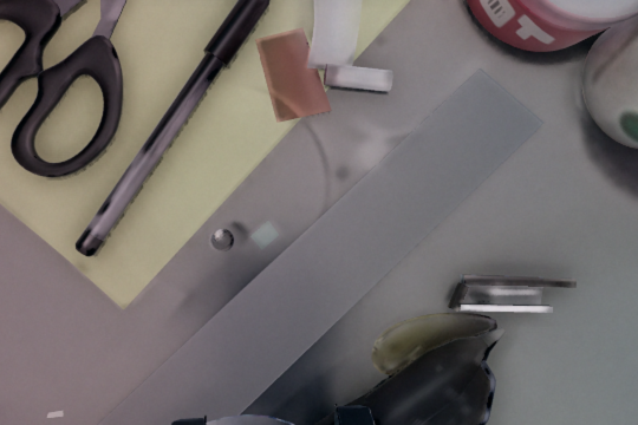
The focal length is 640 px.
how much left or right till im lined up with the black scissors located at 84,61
62mm left

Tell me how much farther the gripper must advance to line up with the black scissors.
roughly 105mm

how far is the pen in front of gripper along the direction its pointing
roughly 96mm

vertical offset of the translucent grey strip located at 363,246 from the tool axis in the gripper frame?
13mm up

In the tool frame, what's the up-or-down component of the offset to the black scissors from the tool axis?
82mm up

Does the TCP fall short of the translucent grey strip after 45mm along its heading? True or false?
true

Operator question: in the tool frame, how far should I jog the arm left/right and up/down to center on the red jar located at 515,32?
97mm right / 91mm up

